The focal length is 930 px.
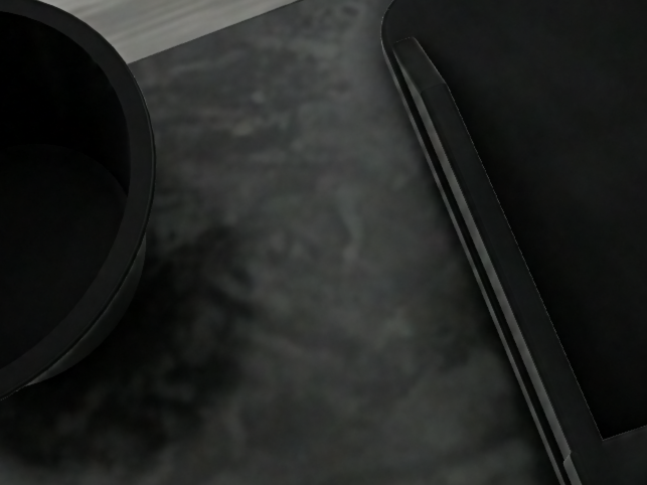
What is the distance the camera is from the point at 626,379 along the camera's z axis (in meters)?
0.363

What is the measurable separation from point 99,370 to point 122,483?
5.1cm

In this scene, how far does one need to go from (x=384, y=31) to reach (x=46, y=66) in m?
0.153

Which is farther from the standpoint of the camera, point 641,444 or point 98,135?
point 98,135

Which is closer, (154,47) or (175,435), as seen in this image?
(175,435)

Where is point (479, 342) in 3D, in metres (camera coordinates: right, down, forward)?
(0.066, 0.042, 0.395)

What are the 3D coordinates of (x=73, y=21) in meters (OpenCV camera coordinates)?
(-0.100, -0.089, 0.373)

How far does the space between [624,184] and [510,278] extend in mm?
74

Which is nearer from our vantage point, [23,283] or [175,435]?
[175,435]

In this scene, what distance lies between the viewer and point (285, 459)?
0.390 metres

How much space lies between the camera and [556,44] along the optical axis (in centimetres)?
41.8

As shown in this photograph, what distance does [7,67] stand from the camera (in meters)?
0.408

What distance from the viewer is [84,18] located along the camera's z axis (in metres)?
1.567

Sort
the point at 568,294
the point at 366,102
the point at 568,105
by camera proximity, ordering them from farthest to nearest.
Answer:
the point at 366,102 → the point at 568,105 → the point at 568,294

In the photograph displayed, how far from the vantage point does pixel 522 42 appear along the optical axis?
421 millimetres

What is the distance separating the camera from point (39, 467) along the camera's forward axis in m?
0.404

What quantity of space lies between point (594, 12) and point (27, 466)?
0.322 m

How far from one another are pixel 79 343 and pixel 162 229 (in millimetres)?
85

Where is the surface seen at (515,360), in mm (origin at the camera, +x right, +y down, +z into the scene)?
(77, 47, 373)

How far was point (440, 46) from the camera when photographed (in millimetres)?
426

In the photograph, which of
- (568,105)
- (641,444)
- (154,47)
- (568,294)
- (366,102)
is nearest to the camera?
(641,444)

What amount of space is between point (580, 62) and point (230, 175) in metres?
0.166

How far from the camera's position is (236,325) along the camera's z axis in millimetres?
413
